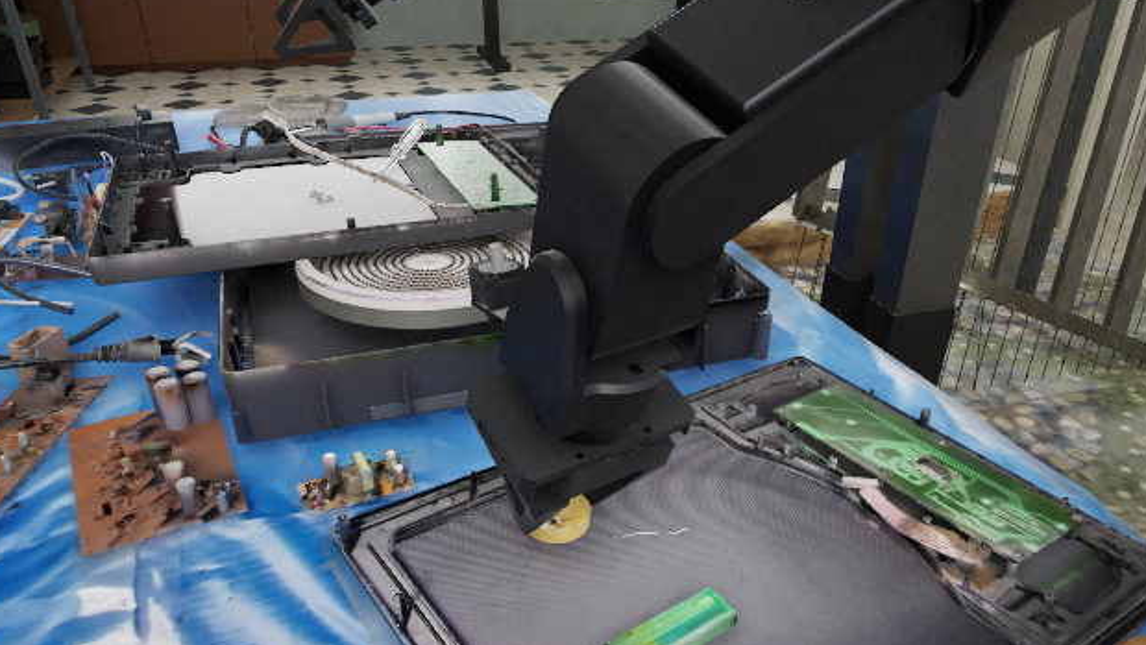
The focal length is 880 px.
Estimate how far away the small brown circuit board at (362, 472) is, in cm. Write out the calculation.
Actual size ≈ 6.6 cm
Opposite edges: (297, 491), (402, 462)
Apparent size = √((402 − 297)² + (491 − 462)²) = 109 px
Depth = focal length × actual size / apparent size = 880 × 6.6 / 109 = 53.3 cm
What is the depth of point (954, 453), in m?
0.576
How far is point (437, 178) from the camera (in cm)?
85.5
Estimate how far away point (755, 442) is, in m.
0.600
